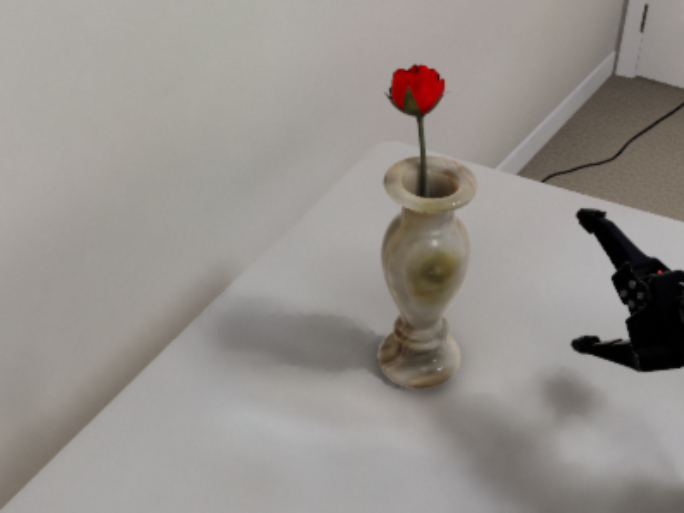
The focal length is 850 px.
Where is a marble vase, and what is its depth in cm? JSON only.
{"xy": [426, 343], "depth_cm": 72.9}
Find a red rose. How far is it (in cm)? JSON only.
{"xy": [416, 98], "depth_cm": 64.2}
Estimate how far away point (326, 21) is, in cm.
139.4
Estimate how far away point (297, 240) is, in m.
0.908
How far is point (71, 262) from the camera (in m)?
1.072
